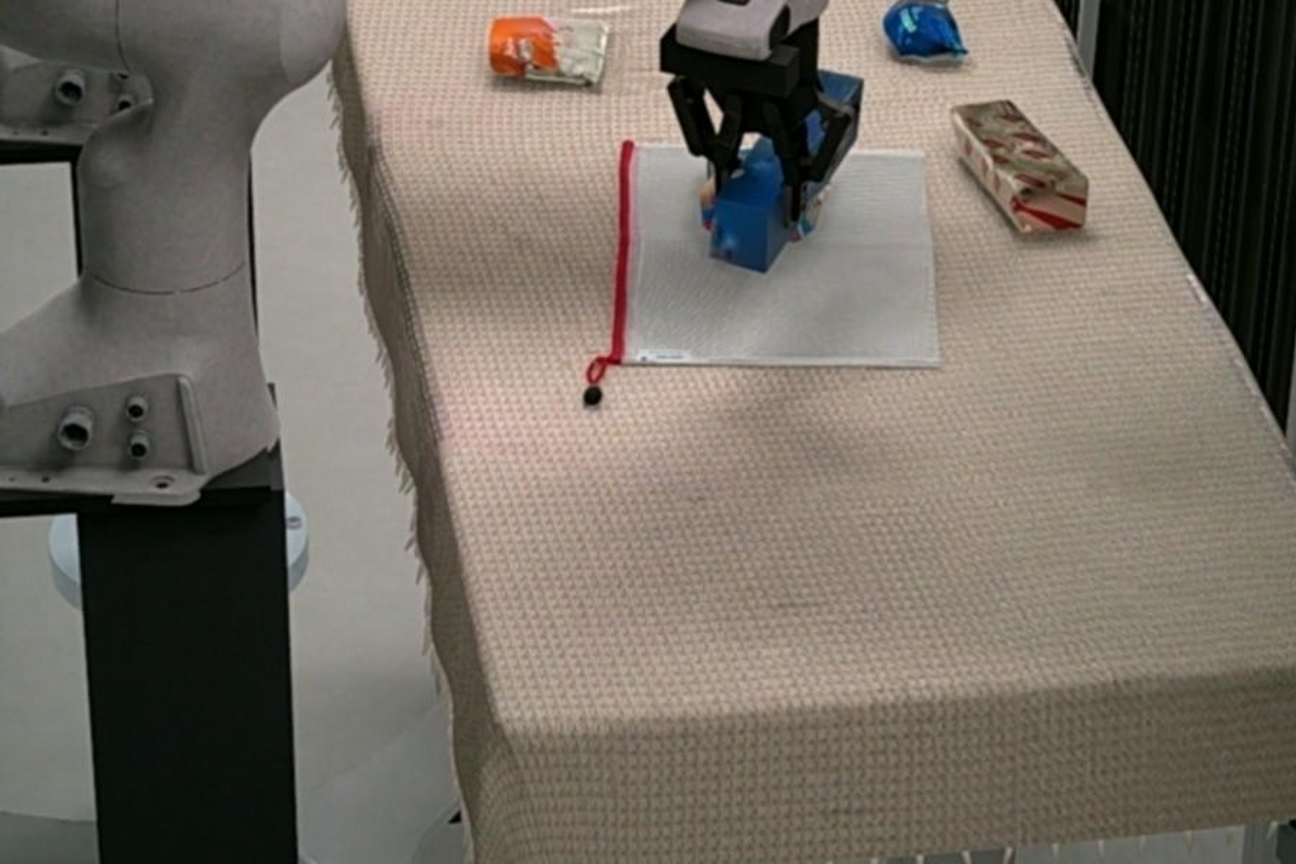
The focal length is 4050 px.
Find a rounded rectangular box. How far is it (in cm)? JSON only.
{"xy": [1043, 172], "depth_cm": 304.9}
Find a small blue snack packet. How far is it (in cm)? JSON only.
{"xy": [928, 19], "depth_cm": 329.1}
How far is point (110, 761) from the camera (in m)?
2.82
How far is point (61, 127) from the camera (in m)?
3.13
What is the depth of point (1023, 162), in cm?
306.1
